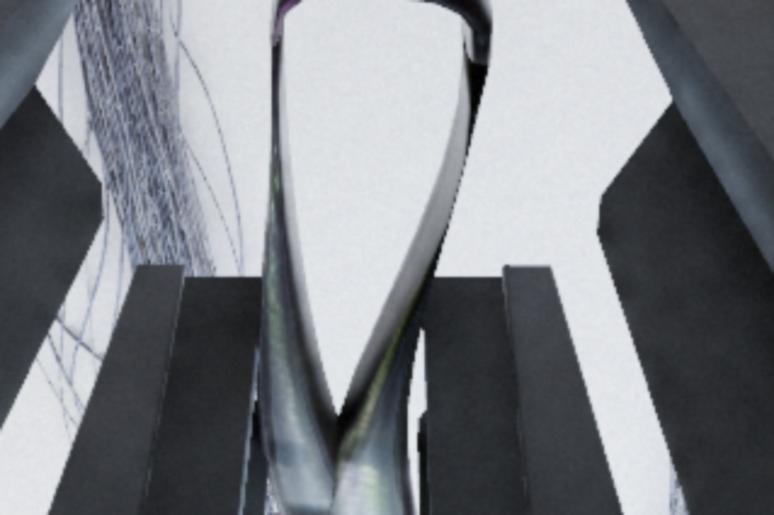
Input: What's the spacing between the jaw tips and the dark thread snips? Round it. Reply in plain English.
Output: Straight-line range from the fingertips to the dark thread snips: 5 centimetres.
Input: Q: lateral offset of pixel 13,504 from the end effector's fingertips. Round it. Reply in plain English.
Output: Relative to the jaws, the side-to-side position of pixel 13,504 is 8 centimetres to the left.
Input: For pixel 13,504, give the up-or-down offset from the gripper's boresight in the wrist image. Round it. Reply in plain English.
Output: Measured in the wrist cam image, pixel 13,504's vertical distance from the end effector's aim line is 14 centimetres down.
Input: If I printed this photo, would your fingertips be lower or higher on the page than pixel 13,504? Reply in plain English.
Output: In the photo, the fingertips appear higher than pixel 13,504.
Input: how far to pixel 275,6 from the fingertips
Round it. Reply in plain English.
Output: Measured at the fingertips, my distance to pixel 275,6 is 1 centimetre.
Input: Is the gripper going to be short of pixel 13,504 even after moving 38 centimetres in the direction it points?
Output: Nope
